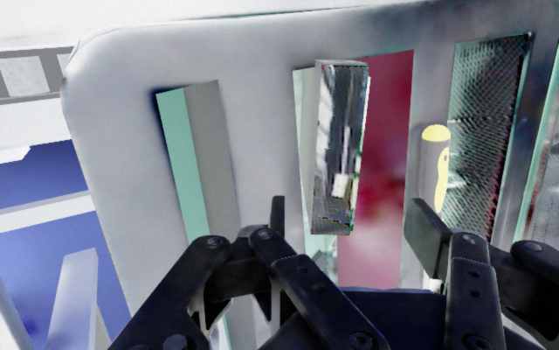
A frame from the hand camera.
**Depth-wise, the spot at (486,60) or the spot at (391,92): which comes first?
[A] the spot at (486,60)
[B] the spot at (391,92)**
B

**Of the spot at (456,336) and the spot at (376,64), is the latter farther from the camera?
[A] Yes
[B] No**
A

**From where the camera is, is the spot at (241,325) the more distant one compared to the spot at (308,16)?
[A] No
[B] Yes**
B

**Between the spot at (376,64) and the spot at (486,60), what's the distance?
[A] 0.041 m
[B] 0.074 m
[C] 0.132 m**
C

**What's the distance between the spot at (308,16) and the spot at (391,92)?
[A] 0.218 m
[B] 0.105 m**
B

